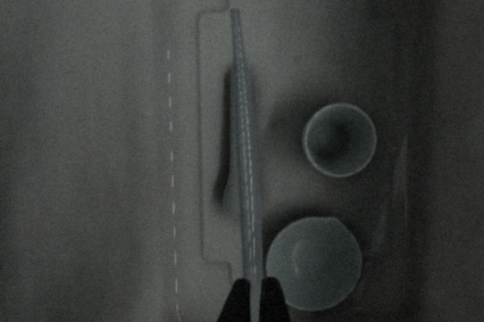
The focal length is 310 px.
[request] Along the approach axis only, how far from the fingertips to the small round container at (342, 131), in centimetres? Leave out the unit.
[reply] 13.3
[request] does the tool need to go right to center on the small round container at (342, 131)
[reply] yes
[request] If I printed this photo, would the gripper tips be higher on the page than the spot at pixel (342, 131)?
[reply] no
